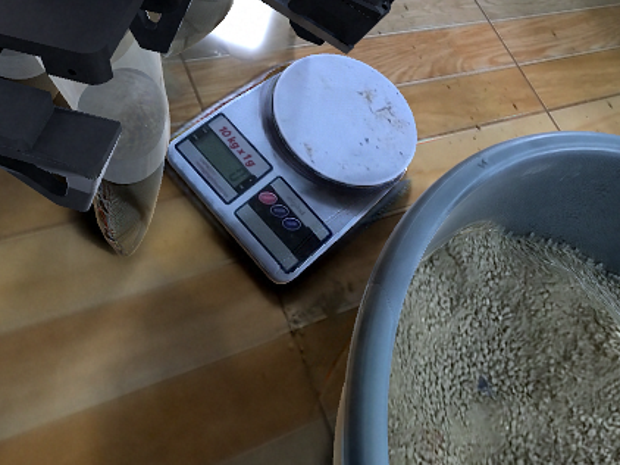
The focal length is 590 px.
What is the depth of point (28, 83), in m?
0.417
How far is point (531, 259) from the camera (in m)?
0.453
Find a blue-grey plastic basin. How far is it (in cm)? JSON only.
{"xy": [595, 209], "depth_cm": 44.9}
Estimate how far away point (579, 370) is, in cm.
42.3
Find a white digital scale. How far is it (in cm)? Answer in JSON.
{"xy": [291, 139], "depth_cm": 48.7}
